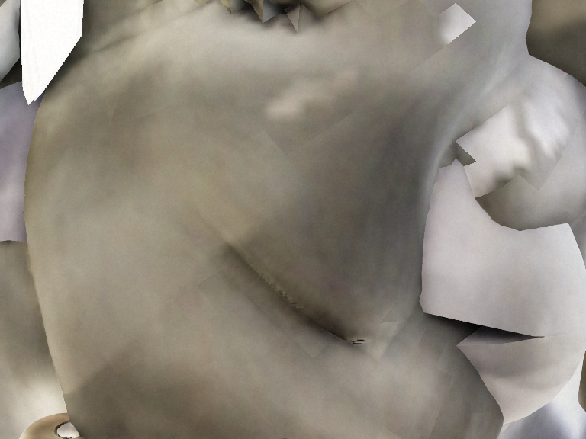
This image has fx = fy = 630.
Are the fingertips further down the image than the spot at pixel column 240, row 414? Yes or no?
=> No
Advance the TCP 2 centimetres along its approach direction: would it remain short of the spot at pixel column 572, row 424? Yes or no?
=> Yes
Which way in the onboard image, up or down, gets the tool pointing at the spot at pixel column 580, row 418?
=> Down
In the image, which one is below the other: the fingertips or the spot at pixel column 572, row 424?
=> The spot at pixel column 572, row 424
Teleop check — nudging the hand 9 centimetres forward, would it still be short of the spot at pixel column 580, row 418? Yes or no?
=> No
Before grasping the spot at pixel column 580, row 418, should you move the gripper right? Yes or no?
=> Yes
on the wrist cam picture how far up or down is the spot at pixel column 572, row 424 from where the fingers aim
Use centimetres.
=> 5.8 centimetres down
